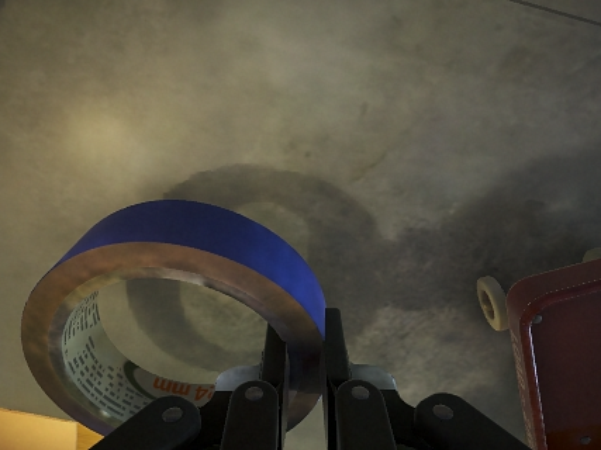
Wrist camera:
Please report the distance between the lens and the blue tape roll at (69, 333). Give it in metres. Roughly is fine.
0.13 meters.
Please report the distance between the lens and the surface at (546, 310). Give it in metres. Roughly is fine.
0.14 meters.
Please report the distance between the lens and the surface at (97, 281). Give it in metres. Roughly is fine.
0.11 meters.
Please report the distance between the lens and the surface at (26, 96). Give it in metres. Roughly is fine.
0.14 meters.
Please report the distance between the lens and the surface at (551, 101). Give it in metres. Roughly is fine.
0.14 meters.
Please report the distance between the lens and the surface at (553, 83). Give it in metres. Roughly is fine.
0.14 meters.
